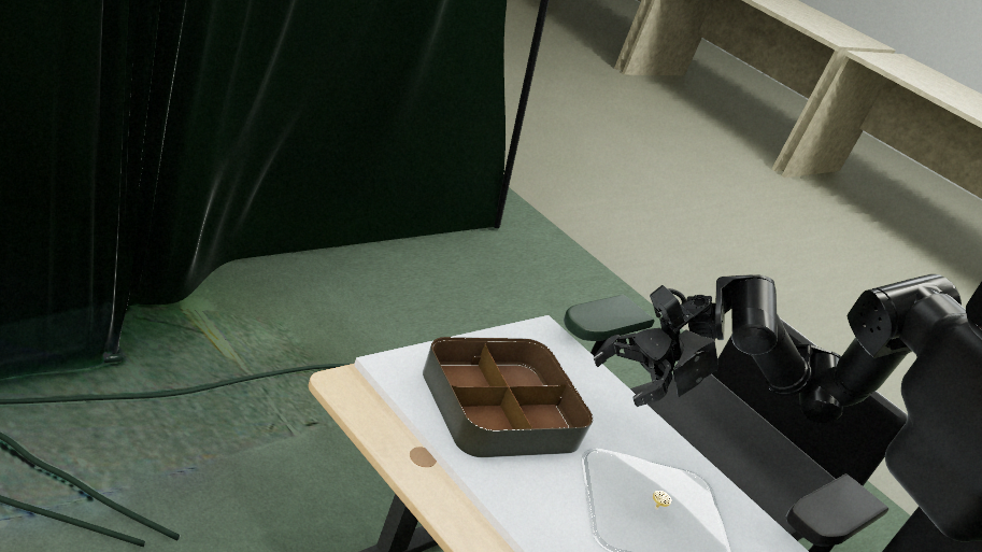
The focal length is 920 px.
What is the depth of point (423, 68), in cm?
281.5
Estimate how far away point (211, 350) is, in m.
2.507
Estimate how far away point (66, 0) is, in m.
1.751
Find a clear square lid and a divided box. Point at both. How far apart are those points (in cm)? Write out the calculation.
Clear square lid: pixel (639, 495), depth: about 161.2 cm
Divided box: pixel (513, 380), depth: about 178.3 cm
Difference across the image: about 28.6 cm
Depth difference = 178.3 - 161.2 = 17.1 cm
Straight-line distance = sqrt(difference across the image^2 + depth difference^2) = sqrt(28.6^2 + 17.1^2) = 33.3 cm
